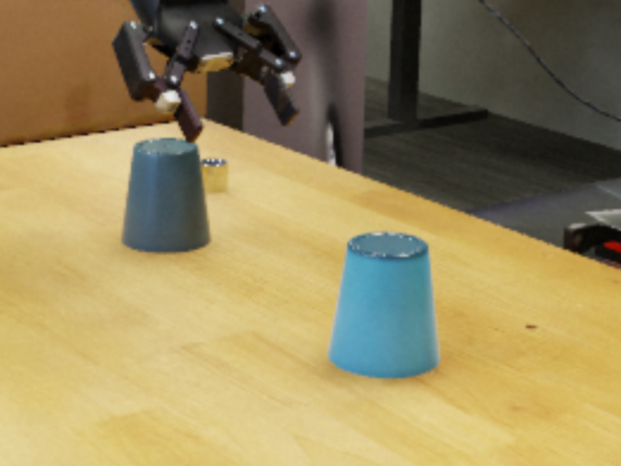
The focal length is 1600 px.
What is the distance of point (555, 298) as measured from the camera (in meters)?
1.248

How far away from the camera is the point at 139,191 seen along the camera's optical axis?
1.325 metres

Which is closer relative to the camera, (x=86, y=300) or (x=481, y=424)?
(x=481, y=424)

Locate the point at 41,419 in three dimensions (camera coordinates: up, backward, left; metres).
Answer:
(-0.118, -1.005, 0.170)

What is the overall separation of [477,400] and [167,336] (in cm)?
23.3

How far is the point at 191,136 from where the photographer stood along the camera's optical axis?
1.209 metres

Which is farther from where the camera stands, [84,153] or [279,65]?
[84,153]

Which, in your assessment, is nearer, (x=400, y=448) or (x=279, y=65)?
(x=400, y=448)

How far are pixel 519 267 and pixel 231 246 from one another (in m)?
0.239

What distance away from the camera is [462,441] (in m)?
0.995

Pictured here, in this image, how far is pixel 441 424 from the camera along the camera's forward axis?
101.8 cm

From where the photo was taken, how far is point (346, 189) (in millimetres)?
1528

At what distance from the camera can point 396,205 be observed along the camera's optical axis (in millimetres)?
1478

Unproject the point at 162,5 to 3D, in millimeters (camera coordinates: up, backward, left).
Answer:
(179, -1248, 116)

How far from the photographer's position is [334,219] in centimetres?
143.1

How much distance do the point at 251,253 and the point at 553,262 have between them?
0.248 meters

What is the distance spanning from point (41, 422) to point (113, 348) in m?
0.131

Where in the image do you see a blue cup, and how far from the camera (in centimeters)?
(377,269), 107.2 centimeters
